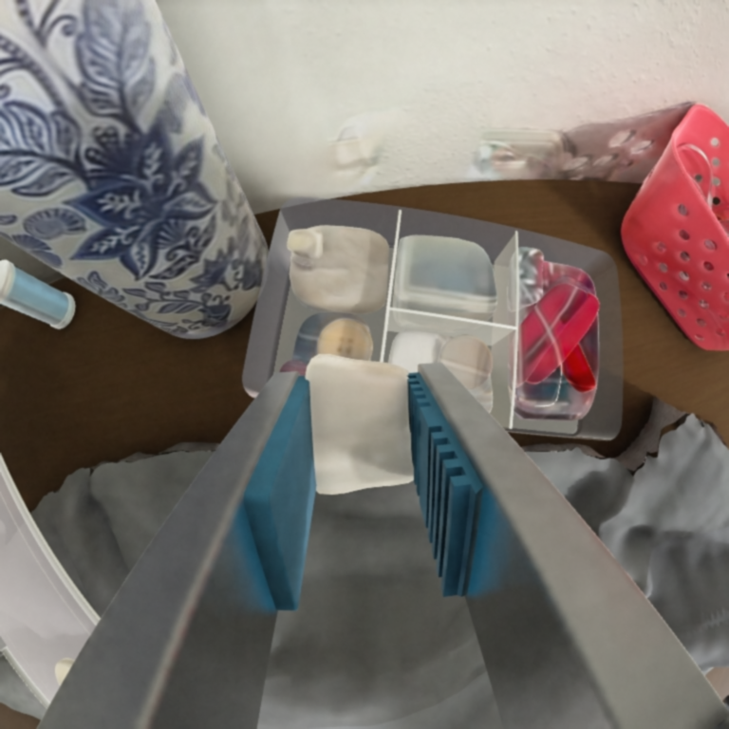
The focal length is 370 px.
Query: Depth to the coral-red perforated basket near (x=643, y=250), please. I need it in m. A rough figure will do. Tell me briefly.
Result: 0.17 meters, roughly.
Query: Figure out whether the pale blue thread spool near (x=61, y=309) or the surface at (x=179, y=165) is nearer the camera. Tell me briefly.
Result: Looks like the surface at (x=179, y=165).
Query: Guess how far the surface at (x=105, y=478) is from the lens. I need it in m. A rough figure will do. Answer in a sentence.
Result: The camera is 0.13 meters from the surface at (x=105, y=478).
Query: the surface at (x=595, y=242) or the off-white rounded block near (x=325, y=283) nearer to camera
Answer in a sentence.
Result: The off-white rounded block near (x=325, y=283) is closer to the camera.
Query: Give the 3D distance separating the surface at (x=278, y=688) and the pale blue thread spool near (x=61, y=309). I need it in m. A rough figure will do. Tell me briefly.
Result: Close to 0.23 meters.
